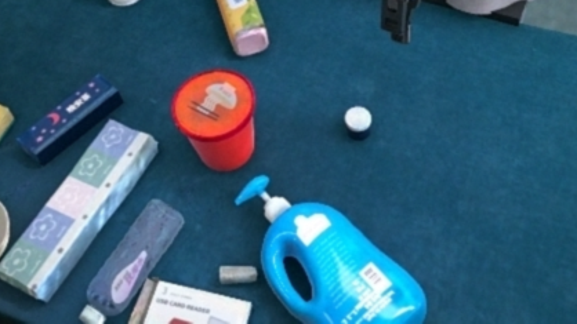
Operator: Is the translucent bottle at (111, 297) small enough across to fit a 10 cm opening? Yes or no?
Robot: Yes
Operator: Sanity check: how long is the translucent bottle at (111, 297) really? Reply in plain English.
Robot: Approximately 17 cm.
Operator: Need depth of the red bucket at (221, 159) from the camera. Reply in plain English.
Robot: Roughly 114 cm.
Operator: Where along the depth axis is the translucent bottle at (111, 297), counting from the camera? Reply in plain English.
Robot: It's about 103 cm away.
